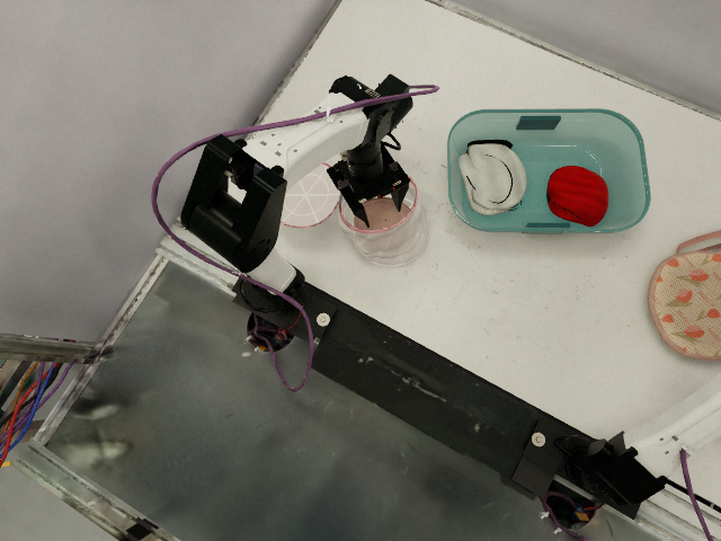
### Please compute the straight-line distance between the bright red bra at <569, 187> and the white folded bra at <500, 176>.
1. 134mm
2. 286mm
1.

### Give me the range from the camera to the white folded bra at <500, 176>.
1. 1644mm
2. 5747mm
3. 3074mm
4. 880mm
4.

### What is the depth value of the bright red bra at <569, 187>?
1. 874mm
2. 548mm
1.

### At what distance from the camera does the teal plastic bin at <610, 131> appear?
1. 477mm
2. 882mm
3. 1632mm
2.

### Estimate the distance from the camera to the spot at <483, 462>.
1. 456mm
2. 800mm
2.

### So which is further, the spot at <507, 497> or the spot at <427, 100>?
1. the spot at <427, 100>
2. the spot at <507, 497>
1.

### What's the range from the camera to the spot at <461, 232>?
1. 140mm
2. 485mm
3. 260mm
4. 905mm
4.

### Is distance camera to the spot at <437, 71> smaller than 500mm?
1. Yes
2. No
2.

